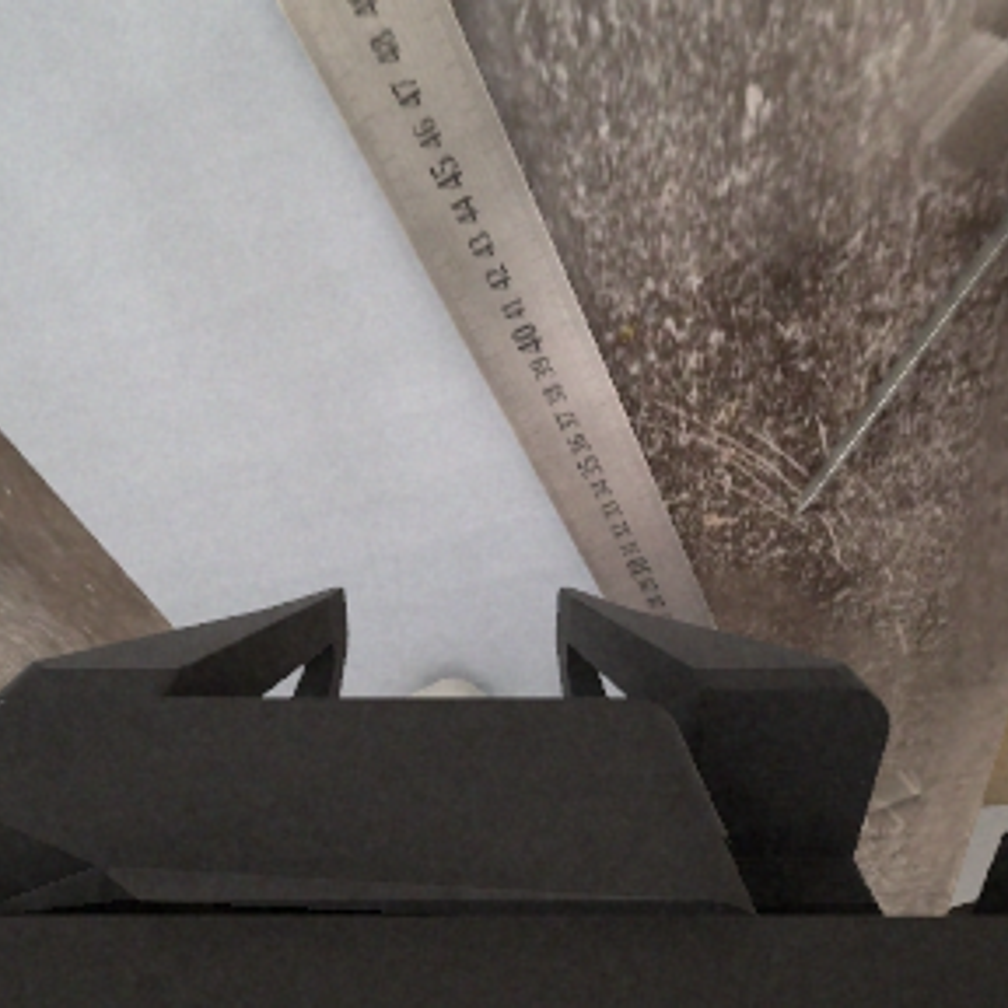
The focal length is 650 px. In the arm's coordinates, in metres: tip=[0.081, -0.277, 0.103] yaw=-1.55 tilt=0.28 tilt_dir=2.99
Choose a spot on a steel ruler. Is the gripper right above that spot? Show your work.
Steel ruler: at (383, 92)
Spot straight below the gripper: (469, 426)
Offset right in the picture ≈ -0.021 m
Offset up in the picture ≈ 0.093 m
Picture right, in the arm's axes = (cos(yaw), sin(yaw)) = (cos(-1.55), sin(-1.55)) = (0.021, -1.000)
Picture up, in the arm's axes = (-sin(yaw), cos(yaw)) = (1.000, 0.021)
Move = offset right × picture right + offset up × picture up = -0.021 × (0.021, -1.000) + 0.093 × (1.000, 0.021) = (0.093, 0.023) m
New position = tip + move = (0.081, -0.277) + (0.093, 0.023) = (0.174, -0.254) m
Distance to move = √(0.093² + 0.023²) = 0.096 m
Lined up (within 0.02 m)? 0.096 ≥ 0.02, so no
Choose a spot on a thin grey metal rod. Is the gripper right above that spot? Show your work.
Thin grey metal rod: at (978, 267)
Spot straight below the gripper: (469, 426)
Offset right in the picture ≈ 0.137 m
Offset up in the picture ≈ 0.055 m
Picture right, in the arm's axes = (cos(yaw), sin(yaw)) = (cos(-1.55), sin(-1.55)) = (0.021, -1.000)
Picture up, in the arm's axes = (-sin(yaw), cos(yaw)) = (1.000, 0.021)
Move = offset right × picture right + offset up × picture up = 0.137 × (0.021, -1.000) + 0.055 × (1.000, 0.021) = (0.058, -0.136) m
New position = tip + move = (0.081, -0.277) + (0.058, -0.136) = (0.139, -0.413) m
Distance to move = √(0.058² + (-0.136)²) = 0.148 m
Lined up (within 0.02 m)? 0.148 ≥ 0.02, so no
